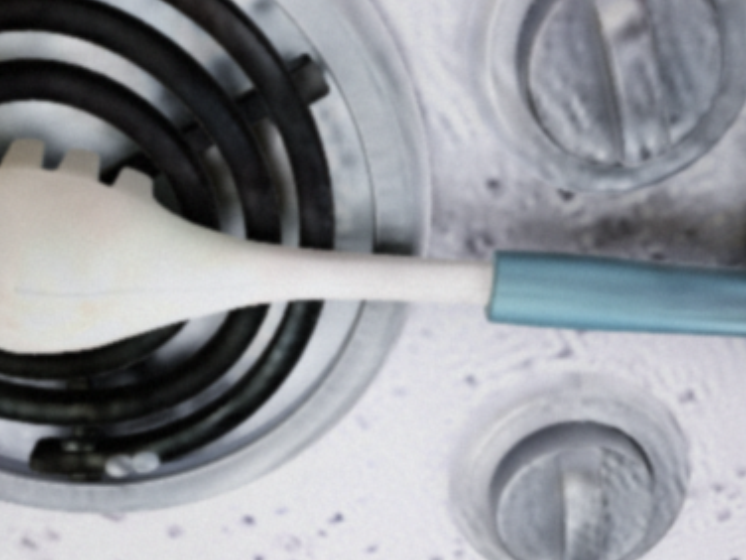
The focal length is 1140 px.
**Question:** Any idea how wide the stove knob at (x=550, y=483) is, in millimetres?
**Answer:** 37mm

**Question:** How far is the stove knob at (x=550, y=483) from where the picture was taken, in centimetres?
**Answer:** 24.5cm

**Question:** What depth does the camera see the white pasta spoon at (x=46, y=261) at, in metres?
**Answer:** 0.185m

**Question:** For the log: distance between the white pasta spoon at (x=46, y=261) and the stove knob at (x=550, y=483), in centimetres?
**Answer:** 11.3cm

